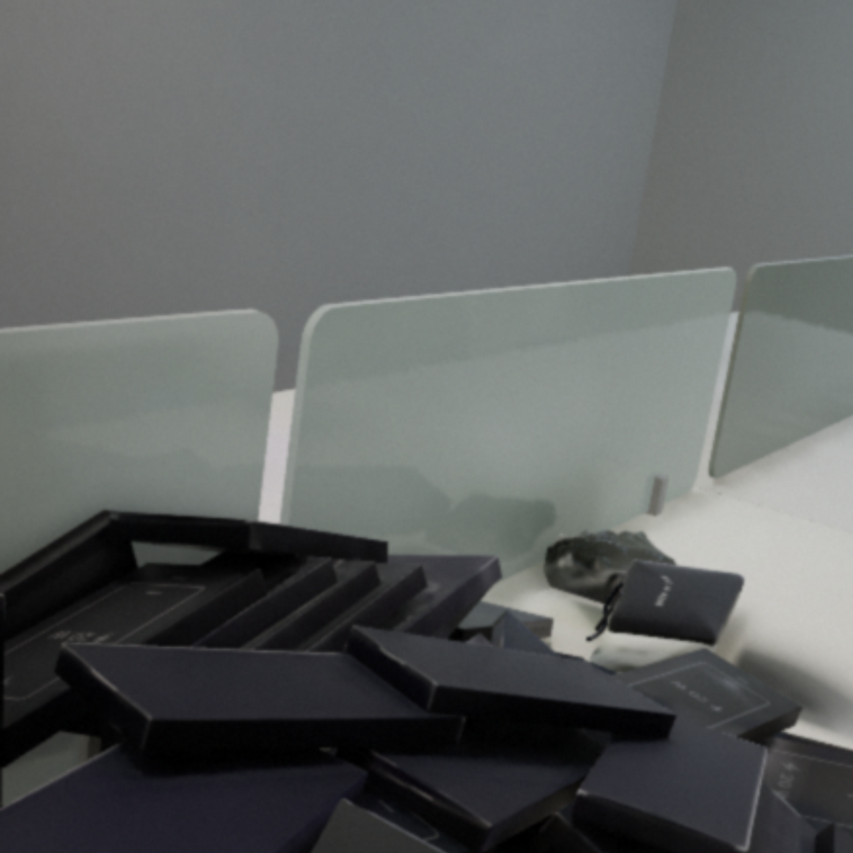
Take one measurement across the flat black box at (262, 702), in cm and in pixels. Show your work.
True span ≈ 17.4 cm
Edge pixels: (80, 695), (422, 709)
Apparent span = √((422 − 80)² + (709 − 695)²) = 342 px
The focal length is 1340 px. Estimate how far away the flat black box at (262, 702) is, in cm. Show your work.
Distance = focal length × true span / apparent span = 1340 × 17.4 / 342 = 68.2 cm
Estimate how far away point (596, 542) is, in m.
1.396
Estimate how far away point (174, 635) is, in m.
0.733
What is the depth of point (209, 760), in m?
0.632
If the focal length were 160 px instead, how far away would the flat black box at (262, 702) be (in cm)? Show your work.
Distance = focal length × true span / apparent span = 160 × 17.4 / 342 = 8.1 cm
